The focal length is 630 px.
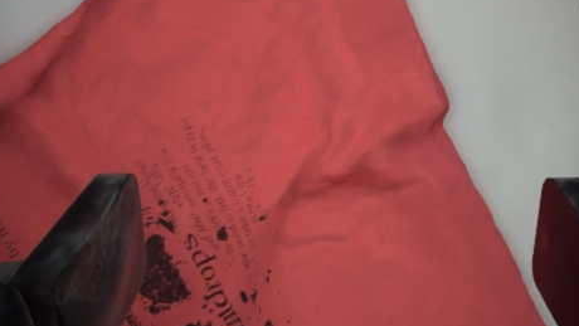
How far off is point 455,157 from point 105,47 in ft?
0.811

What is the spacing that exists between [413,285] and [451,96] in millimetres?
141

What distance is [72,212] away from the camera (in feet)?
0.328

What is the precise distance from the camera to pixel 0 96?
388 mm

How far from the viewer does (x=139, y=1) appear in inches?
15.43

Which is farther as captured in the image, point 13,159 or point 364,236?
point 364,236

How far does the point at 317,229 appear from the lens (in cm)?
44.2

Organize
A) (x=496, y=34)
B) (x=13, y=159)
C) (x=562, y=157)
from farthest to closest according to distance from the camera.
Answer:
(x=562, y=157)
(x=496, y=34)
(x=13, y=159)

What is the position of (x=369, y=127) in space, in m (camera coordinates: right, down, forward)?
(0.055, -0.024, 0.428)

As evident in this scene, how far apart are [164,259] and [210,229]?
0.037m

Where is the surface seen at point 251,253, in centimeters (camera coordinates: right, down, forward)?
(-2.6, 6.2, 43.6)

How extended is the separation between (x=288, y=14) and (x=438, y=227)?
0.186m

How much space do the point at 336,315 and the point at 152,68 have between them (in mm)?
216

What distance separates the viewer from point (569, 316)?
0.101 metres

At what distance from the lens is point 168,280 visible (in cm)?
43.2

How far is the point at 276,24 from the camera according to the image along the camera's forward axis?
407 millimetres

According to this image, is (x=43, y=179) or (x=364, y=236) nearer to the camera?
(x=43, y=179)

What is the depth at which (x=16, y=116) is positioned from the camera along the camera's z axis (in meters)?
0.394

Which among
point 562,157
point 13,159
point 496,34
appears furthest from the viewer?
point 562,157

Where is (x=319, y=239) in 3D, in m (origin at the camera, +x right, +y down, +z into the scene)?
(0.021, 0.054, 0.444)

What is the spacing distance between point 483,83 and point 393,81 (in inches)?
2.73

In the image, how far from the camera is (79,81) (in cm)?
39.7

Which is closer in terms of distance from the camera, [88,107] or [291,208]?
[88,107]
